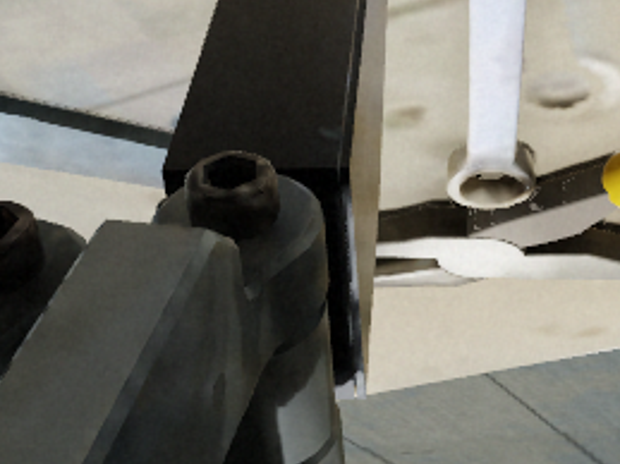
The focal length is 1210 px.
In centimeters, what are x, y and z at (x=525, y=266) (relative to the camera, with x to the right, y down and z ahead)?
(4.4, 0.7, 24.9)

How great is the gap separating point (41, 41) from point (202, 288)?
0.155 m

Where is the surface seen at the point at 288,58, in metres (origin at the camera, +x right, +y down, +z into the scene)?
(-0.002, -0.013, 0.087)

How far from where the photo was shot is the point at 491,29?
186mm

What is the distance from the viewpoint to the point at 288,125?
0.264 feet

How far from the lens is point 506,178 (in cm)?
23.3

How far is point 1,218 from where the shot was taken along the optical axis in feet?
0.225

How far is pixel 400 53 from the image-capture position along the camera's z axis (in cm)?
20.1

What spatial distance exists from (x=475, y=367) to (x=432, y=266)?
75mm

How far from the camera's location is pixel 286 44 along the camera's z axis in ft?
0.293

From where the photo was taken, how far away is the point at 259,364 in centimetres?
6.8

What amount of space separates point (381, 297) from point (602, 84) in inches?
3.77

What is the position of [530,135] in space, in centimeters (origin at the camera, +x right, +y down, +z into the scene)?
(4.1, -1.8, 22.1)

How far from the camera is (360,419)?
3.527 feet

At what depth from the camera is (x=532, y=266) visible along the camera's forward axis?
249mm
